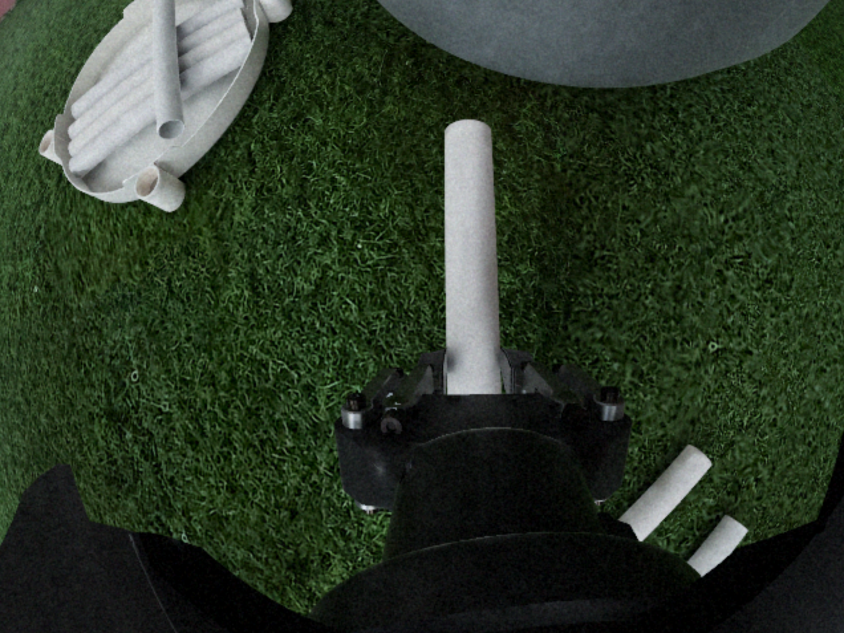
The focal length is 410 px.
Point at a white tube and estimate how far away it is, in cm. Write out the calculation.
Position in the image: (461, 157)
Endpoints: (446, 257), (496, 256)
Size in the image = sqrt((496 - 446)**2 + (257 - 256)**2) = 50 px
Real size ~ 2.8 cm
Depth = focal length * real size / size in the image = 410 * 2.8 / 50 = 23.0 cm
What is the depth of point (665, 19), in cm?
20.6
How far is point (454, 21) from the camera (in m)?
0.25
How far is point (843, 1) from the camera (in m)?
0.45
